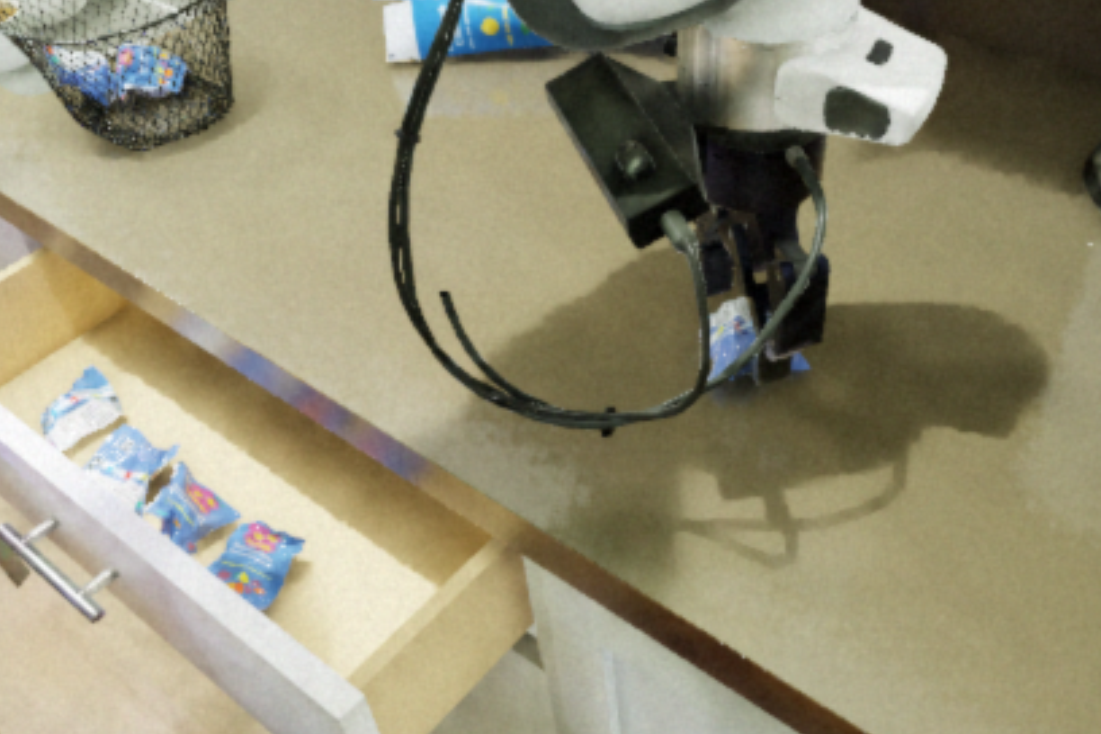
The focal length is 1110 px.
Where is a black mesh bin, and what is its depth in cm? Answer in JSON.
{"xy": [111, 133], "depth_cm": 93.3}
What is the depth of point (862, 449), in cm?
64.4
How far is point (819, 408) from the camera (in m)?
0.669
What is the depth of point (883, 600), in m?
0.572
